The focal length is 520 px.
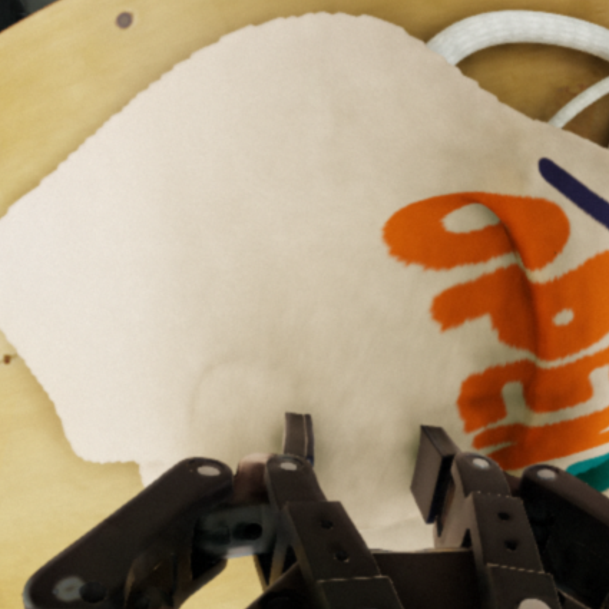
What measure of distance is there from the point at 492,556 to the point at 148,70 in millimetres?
202

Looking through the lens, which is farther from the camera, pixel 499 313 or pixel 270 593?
pixel 499 313

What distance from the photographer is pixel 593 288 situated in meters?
0.125

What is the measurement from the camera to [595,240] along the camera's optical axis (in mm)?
125

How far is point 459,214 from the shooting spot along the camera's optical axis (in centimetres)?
14.8

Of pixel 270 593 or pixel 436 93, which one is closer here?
pixel 270 593

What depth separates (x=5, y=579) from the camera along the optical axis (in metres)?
0.238

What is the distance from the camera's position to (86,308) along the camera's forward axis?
186 mm

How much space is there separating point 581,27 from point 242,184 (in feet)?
0.524

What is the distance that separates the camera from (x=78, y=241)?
0.596 ft

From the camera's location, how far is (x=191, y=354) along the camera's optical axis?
171mm

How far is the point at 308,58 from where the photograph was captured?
0.570 ft

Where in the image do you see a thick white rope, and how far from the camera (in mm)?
(486,23), 178 mm

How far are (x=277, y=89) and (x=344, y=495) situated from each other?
0.450 ft

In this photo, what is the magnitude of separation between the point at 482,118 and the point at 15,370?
0.719 ft

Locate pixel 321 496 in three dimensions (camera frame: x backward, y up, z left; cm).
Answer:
(-10.9, -4.2, -0.4)

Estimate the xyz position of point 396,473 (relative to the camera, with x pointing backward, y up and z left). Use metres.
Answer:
(-0.150, -0.050, -0.029)

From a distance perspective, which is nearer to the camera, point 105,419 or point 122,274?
point 122,274
